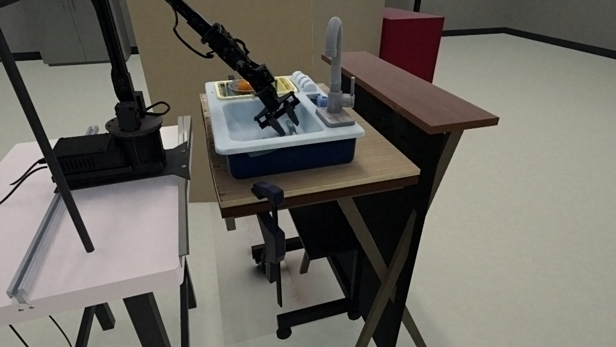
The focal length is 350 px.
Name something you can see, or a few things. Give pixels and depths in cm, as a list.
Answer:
- yellow dish rack (221,97): 77.1 cm

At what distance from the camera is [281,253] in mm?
620

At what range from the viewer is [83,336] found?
992 millimetres

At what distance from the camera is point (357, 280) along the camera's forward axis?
3.737ft

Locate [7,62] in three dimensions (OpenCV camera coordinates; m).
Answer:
(-0.345, -0.128, 0.400)

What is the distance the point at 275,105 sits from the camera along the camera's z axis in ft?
2.365

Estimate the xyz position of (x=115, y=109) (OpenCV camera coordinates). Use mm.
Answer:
(-344, -115, 623)

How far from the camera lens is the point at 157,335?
1.979 feet

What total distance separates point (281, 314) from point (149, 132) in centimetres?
75.6

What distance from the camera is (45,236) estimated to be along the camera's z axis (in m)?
0.551

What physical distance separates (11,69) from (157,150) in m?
0.309

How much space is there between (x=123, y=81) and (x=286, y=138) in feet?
1.042

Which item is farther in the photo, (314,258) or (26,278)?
(314,258)

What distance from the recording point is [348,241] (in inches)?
41.77

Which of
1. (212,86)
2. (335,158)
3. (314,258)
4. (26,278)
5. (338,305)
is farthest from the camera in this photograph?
(338,305)

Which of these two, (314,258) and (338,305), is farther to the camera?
(338,305)

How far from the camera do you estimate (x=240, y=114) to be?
78.7 cm

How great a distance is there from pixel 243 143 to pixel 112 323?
101.7 cm
